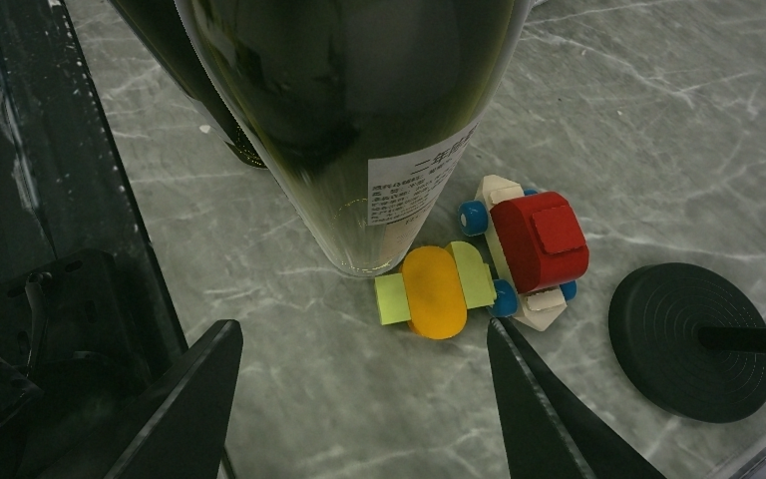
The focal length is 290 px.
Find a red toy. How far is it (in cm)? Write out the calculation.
Pixel: (547, 241)
Edges: (526, 195), (557, 285)
Apparent size = √((557 - 526)² + (285 - 195)²) = 95 px
Actual size ≈ 6.0 cm
Depth = focal length · actual size / apparent size = 290 · 6.0 / 95 = 18.3 cm
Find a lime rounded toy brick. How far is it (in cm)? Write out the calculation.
Pixel: (477, 276)
Edges: (460, 241), (484, 306)
Apparent size = √((484 - 460)² + (306 - 241)²) = 69 px
Actual size ≈ 4.7 cm
Depth = focal length · actual size / apparent size = 290 · 4.7 / 69 = 19.8 cm
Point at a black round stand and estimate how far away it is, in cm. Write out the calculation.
Pixel: (667, 326)
Edges: (687, 263), (687, 418)
Apparent size = 418 - 263 = 155 px
Actual size ≈ 11.2 cm
Depth = focal length · actual size / apparent size = 290 · 11.2 / 155 = 21.0 cm
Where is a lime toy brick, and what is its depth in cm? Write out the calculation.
Pixel: (393, 283)
Edges: (387, 275), (396, 322)
Apparent size = √((396 - 387)² + (322 - 275)²) = 48 px
Actual size ≈ 3.2 cm
Depth = focal length · actual size / apparent size = 290 · 3.2 / 48 = 19.3 cm
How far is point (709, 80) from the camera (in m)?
0.30
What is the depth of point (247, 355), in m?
0.21
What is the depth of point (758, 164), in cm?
28.0
